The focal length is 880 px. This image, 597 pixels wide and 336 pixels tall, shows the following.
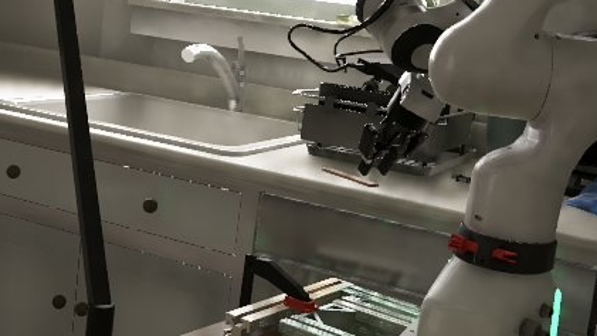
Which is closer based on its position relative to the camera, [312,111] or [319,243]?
[319,243]

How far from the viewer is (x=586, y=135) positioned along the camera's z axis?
1029mm

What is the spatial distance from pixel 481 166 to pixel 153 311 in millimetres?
922

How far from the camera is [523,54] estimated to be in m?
1.00

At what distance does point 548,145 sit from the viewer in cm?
103.0

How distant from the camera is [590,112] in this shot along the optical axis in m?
1.02

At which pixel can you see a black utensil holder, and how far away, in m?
(336, 94), 1.767 m

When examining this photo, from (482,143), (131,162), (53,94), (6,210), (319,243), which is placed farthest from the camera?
(53,94)

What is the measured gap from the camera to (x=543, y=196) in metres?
1.03

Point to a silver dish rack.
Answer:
(315, 125)

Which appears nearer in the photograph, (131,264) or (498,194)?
(498,194)

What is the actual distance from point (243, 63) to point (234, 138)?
0.20m

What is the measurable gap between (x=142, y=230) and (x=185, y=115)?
59.4cm

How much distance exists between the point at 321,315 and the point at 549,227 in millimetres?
320

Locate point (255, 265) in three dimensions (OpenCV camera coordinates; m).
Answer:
(-0.057, 0.131, 1.188)

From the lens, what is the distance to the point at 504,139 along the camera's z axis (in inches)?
71.91

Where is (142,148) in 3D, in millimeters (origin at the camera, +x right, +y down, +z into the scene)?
(-302, -38, 1703)

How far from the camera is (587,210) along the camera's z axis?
5.179ft

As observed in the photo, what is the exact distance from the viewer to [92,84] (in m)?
2.53
